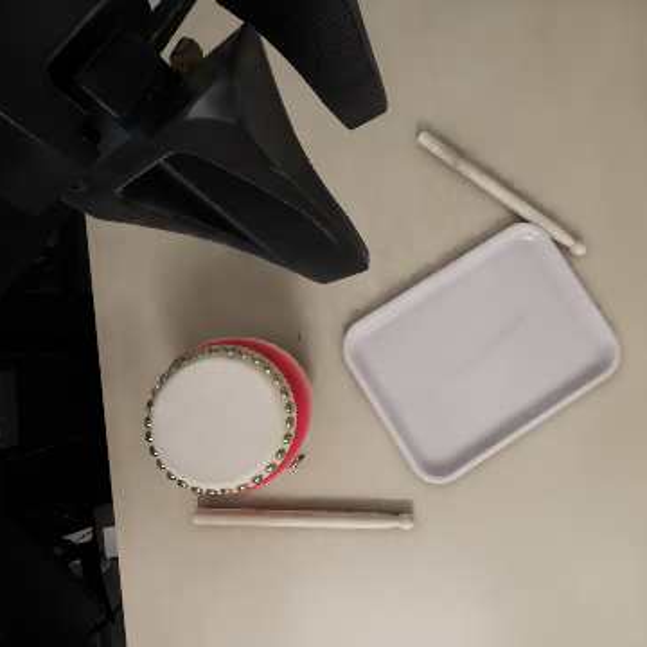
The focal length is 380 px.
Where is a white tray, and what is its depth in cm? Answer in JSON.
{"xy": [509, 301], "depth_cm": 42.4}
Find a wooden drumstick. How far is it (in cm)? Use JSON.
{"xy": [236, 518], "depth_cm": 38.7}
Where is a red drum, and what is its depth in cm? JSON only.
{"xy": [198, 412], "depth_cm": 30.5}
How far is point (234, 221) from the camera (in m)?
0.107
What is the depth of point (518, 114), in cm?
44.3
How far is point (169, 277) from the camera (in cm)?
41.8
